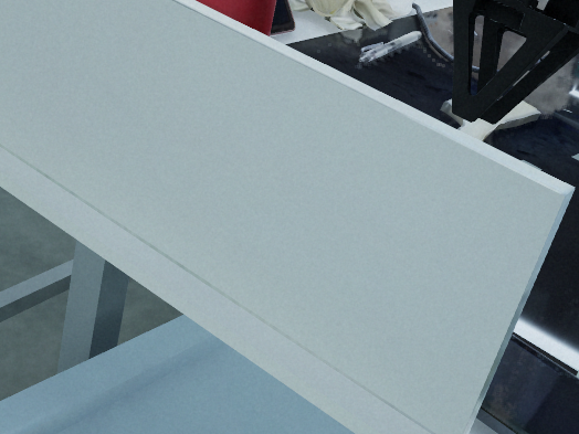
The distance between the lens and the point at (x=577, y=405) is 495 mm.
Of the point at (x=230, y=383) and the point at (x=479, y=104), the one sitting further away is the point at (x=230, y=383).
In the depth comparison of the point at (x=515, y=109) and the point at (x=470, y=98), the closer one is the point at (x=470, y=98).
The range from the camera to the point at (x=208, y=371) is 641 mm.
In the real scene, the point at (x=515, y=109) and the point at (x=470, y=98) are separated by 344 mm, point to point.
In camera coordinates, the point at (x=222, y=421) has a depth of 604 mm.
